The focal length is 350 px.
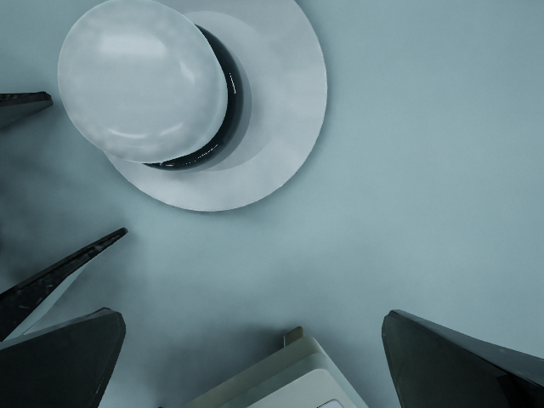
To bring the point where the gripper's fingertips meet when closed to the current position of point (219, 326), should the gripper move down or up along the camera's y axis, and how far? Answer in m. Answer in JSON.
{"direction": "down", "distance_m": 0.047}

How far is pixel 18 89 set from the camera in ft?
0.670

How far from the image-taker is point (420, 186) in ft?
0.702

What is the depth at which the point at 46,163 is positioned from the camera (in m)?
0.212

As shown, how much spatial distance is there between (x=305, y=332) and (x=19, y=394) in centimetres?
17.7

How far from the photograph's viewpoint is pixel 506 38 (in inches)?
7.85

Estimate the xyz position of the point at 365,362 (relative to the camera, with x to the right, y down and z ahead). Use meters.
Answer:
(0.062, 0.105, 0.235)

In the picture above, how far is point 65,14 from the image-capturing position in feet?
0.647

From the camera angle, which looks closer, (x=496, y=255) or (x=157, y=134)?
(x=157, y=134)

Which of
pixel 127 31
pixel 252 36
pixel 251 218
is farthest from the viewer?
pixel 251 218

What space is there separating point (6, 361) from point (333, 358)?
7.98 inches

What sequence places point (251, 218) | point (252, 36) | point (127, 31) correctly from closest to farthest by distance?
point (127, 31) < point (252, 36) < point (251, 218)

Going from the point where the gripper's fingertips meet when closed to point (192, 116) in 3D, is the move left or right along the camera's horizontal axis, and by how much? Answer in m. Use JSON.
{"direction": "left", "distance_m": 0.019}

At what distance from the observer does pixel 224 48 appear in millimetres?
156

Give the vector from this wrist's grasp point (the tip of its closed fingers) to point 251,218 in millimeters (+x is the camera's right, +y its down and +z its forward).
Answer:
(-5, -24, 104)

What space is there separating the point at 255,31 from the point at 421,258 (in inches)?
6.58

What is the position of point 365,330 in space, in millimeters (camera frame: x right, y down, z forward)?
(60, 82, 230)

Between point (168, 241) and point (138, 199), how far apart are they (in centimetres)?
3.2

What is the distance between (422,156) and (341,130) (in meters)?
0.051

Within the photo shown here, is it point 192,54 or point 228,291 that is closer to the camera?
point 192,54

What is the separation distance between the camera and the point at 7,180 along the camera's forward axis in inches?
8.40

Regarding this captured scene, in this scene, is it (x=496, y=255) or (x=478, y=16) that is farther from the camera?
(x=496, y=255)

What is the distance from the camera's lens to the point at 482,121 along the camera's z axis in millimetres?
207

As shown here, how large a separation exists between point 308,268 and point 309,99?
10.2 cm

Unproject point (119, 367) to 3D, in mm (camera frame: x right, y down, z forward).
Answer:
(-101, 108, 235)

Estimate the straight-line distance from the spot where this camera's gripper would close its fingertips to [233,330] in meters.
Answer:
0.128

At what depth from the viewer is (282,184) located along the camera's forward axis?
20.5 centimetres
